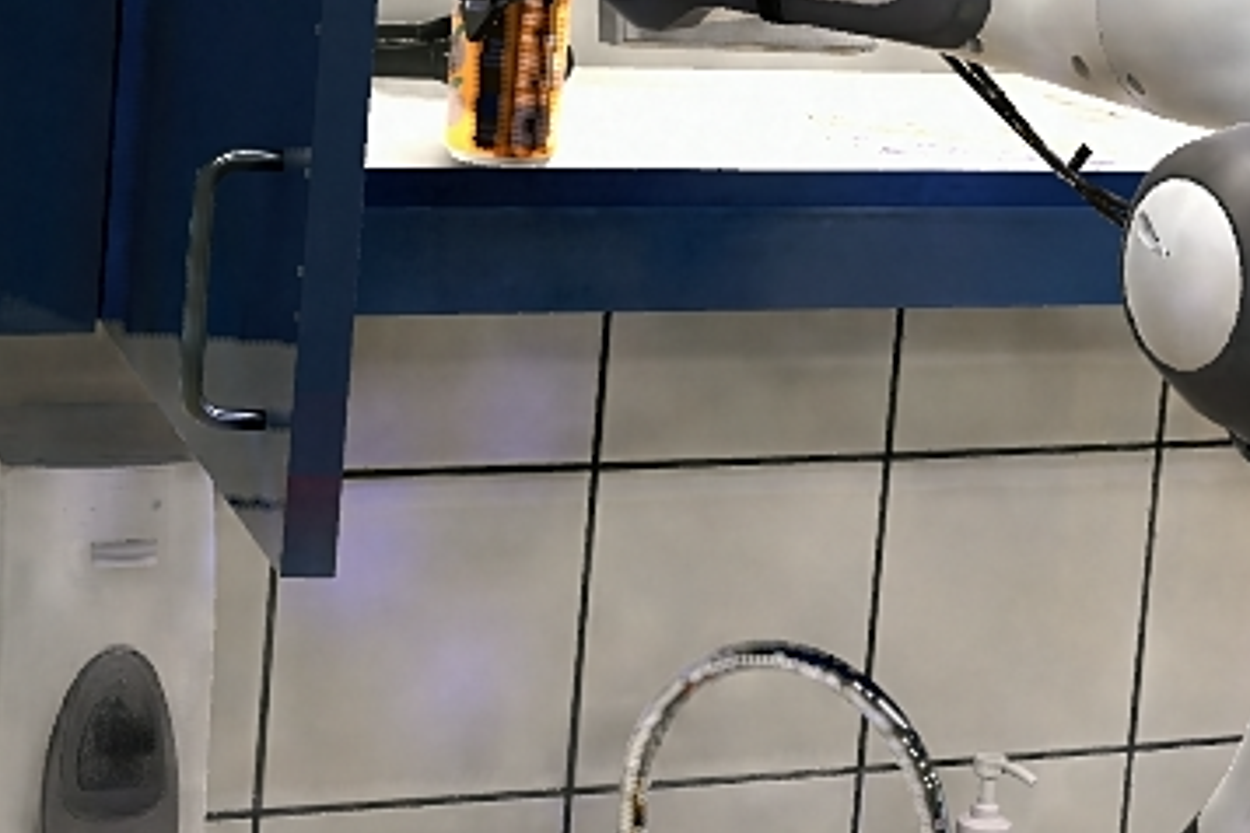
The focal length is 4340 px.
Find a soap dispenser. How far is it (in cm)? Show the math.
Location: (89, 796)
Edge pixels: (49, 743), (175, 743)
Size in pixels = 175 - 49 = 126 px
True size ≈ 7.0 cm
Depth = focal length × true size / size in pixels = 4340 × 7.0 / 126 = 241.1 cm
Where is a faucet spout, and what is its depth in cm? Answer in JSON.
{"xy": [733, 659], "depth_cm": 250.3}
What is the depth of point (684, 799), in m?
2.66
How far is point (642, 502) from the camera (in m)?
2.61
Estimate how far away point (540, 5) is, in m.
2.14
